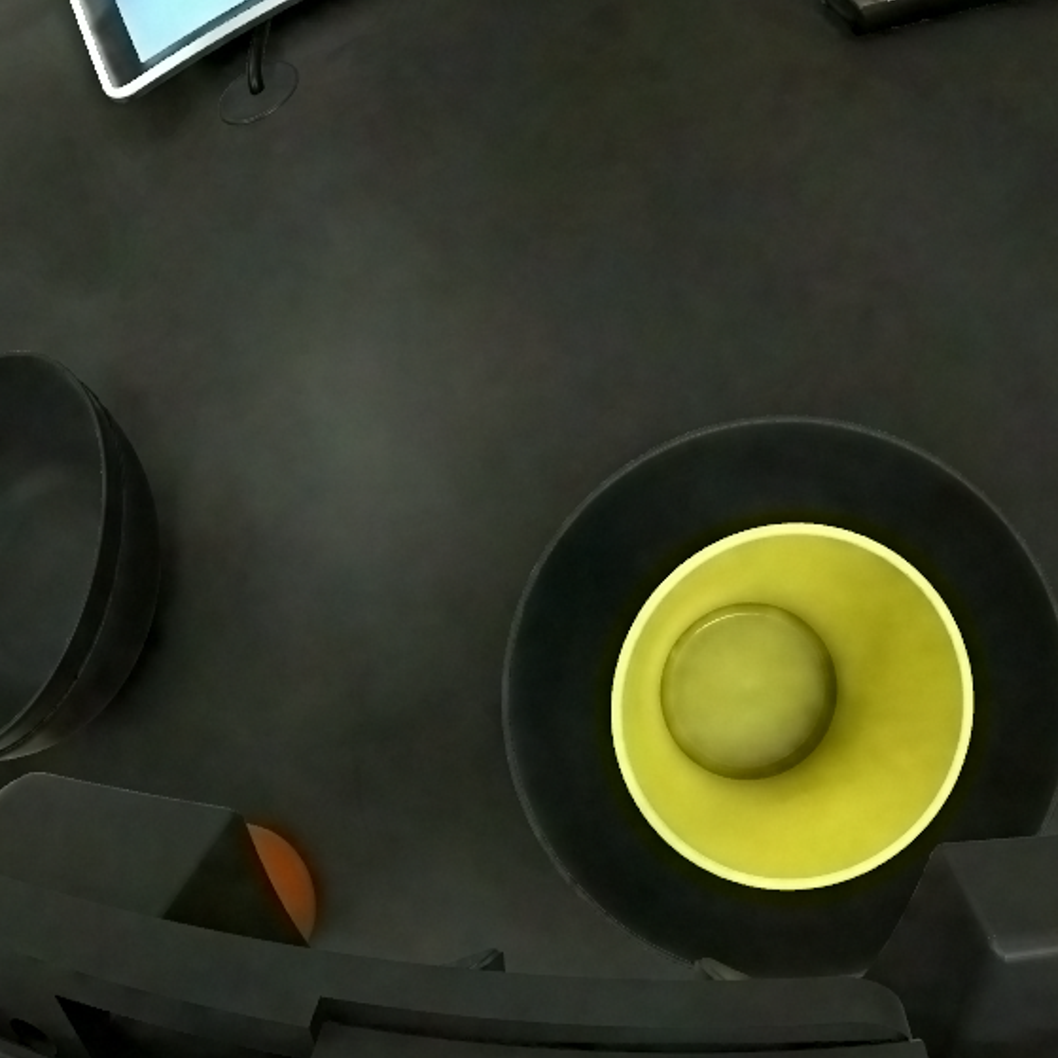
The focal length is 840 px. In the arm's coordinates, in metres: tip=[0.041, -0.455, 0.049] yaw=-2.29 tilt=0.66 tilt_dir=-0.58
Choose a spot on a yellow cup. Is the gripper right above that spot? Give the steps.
Yellow cup: pixel (750, 733)
Spot straight below the gripper: (640, 905)
Offset right in the picture ≈ 0.031 m
Offset up in the picture ≈ 0.054 m
Picture right, in the arm's axes = (cos(yaw), sin(yaw)) = (cos(-2.29), sin(-2.29)) = (-0.659, -0.752)
Picture up, in the arm's axes = (-sin(yaw), cos(yaw)) = (0.752, -0.659)
Move = offset right * picture right + offset up * picture up = 0.031 * (-0.659, -0.752) + 0.054 * (0.752, -0.659) = (0.020, -0.059) m
Goal = tip + move = (0.041, -0.455) + (0.020, -0.059) = (0.061, -0.514) m
Length of the move = sqrt(0.020^2 + (-0.059)^2) = 0.062 m
Lined up (within 0.02 m)? 0.062 >= 0.02, so no
